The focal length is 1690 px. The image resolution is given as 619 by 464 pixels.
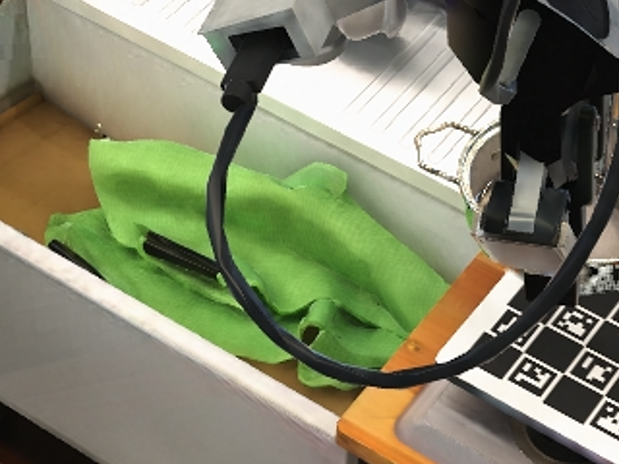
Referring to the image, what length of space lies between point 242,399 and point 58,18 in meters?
0.296

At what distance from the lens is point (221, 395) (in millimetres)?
811

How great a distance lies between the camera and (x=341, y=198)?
91.4 cm

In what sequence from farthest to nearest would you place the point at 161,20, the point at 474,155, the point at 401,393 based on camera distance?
the point at 161,20
the point at 401,393
the point at 474,155

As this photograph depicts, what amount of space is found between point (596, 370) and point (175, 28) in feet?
1.108

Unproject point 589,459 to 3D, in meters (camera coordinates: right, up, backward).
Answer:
(0.118, -0.096, -0.711)

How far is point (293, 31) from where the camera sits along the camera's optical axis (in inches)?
21.17

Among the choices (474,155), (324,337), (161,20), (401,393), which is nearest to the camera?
(474,155)

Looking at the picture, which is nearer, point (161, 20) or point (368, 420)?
point (368, 420)

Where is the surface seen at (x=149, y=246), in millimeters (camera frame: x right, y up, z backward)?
(-87, -8, -918)

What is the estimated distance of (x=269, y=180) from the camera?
0.911m

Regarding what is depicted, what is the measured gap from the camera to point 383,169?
2.934ft

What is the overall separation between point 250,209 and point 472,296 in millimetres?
151

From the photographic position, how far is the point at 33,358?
2.957 feet

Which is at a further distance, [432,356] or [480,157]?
[432,356]

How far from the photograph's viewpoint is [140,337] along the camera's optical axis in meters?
0.823

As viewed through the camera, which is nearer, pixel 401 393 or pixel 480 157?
pixel 480 157

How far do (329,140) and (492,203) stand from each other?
321mm

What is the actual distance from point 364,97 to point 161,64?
0.399ft

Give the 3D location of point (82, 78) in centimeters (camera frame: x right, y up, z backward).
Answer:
(-13.6, 9.2, -100.7)

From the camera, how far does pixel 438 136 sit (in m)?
0.898

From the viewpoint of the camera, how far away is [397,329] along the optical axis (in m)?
0.907

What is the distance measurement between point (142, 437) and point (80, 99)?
23.9cm
